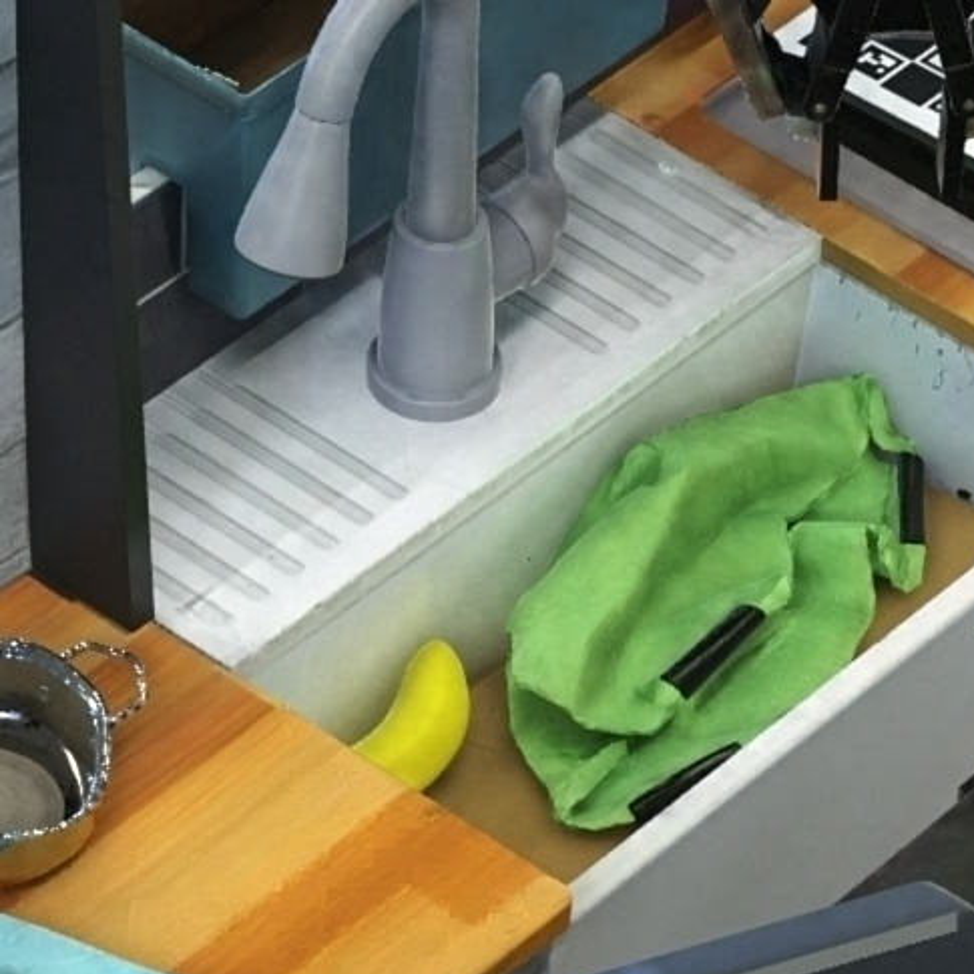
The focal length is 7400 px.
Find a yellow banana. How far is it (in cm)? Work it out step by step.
Position in the image: (420, 725)
Edges: (397, 695), (461, 740)
Span in pixels = √((461 − 397)² + (740 − 695)²) = 78 px
Physical span ≈ 2.8 cm
Depth = focal length × physical span / span in pixels = 7400 × 2.8 / 78 = 265.6 cm
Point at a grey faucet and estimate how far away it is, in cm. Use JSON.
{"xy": [296, 227], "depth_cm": 252.2}
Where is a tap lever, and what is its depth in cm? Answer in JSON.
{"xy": [541, 185], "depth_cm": 268.2}
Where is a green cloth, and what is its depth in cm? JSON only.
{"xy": [631, 631], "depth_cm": 269.3}
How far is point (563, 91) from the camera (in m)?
2.735
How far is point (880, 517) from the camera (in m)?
2.779
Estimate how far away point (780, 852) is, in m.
2.626
